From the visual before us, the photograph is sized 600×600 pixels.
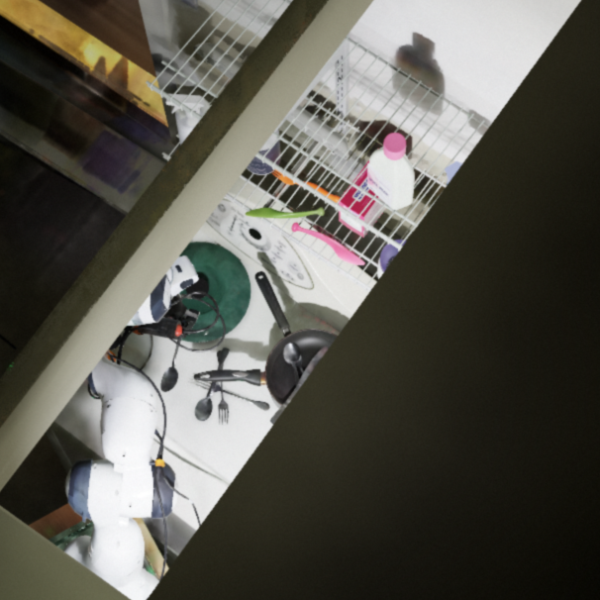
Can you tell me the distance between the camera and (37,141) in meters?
5.323

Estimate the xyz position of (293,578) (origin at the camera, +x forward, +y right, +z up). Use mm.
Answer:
(2285, -8, -340)

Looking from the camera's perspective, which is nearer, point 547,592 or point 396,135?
point 547,592

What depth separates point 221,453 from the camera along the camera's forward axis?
13.872ft

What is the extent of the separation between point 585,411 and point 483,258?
0.236m

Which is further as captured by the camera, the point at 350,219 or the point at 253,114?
the point at 350,219

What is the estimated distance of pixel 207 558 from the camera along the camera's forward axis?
2295 millimetres

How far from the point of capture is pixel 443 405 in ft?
7.698

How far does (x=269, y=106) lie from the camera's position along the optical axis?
8.436 feet

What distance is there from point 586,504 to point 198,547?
1.575 feet

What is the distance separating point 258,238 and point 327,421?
6.463 feet

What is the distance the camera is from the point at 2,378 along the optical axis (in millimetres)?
2383

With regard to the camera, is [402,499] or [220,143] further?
[220,143]

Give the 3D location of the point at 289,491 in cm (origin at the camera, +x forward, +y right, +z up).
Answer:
(231.8, -1.3, -23.7)

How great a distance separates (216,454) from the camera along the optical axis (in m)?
4.228

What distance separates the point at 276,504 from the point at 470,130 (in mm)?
1670

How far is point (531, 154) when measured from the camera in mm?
2447
